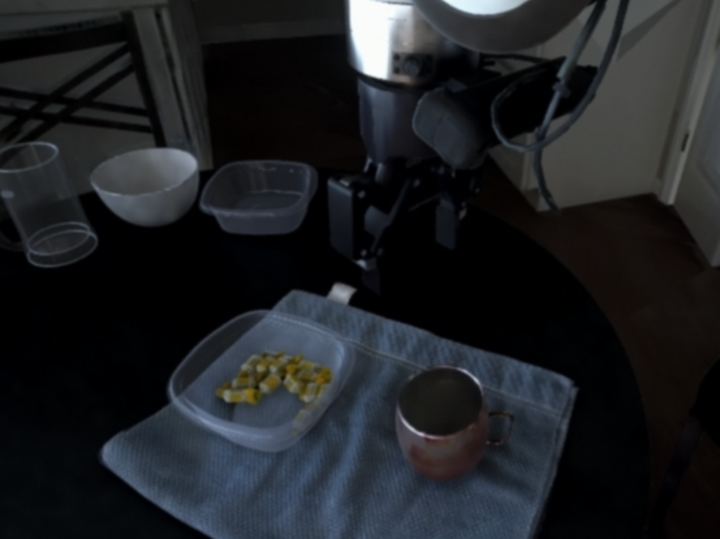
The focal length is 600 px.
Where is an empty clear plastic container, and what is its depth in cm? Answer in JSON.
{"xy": [259, 207], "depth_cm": 103.4}
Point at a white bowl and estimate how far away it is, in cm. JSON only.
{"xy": [163, 181], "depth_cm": 104.3}
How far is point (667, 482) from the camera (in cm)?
126.0
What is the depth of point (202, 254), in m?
0.928
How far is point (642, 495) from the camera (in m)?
0.618
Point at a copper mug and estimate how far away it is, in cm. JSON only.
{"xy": [457, 430], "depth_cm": 66.2}
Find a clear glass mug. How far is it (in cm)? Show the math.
Pixel: (44, 185)
Endpoints: (2, 149), (53, 266)
Apparent span = √((53 - 2)² + (266 - 149)²) = 128 px
Actual span ≈ 17.4 cm
Distance from the camera = focal length × actual span / apparent span = 600 × 17.4 / 128 = 81.6 cm
